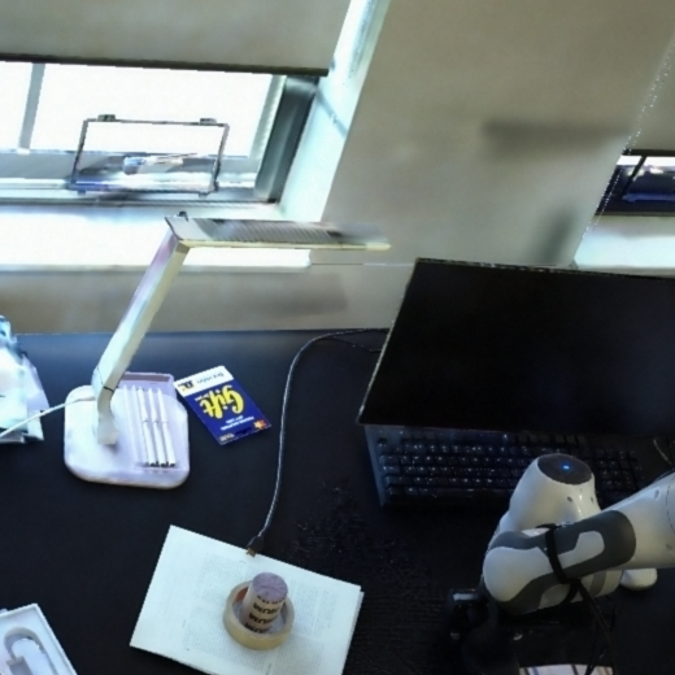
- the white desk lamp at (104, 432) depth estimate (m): 2.63
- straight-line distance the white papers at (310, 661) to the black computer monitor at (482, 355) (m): 0.50
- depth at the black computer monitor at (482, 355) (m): 2.64
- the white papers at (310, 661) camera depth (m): 2.47
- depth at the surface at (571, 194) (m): 3.05
